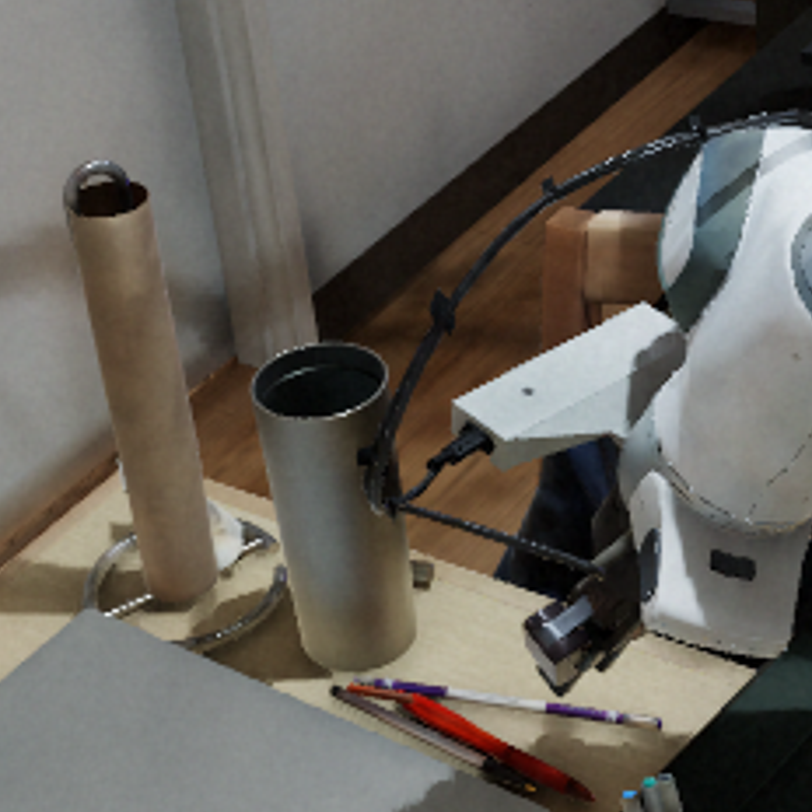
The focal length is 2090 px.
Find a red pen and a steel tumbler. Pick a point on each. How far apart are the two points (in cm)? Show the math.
Red pen: at (502, 754), depth ~ 117.2 cm
Steel tumbler: at (327, 547), depth ~ 121.3 cm
Gap in the image plane ~ 14.6 cm
Depth gap = 121.3 - 117.2 = 4.1 cm
Straight-line distance = sqrt(gap in the image plane**2 + depth gap**2) = sqrt(14.6**2 + 4.1**2) = 15.2 cm
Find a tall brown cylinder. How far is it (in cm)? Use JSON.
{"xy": [134, 271], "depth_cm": 121.2}
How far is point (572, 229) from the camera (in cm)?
149.5
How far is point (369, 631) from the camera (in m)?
1.245
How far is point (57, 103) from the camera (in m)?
2.610
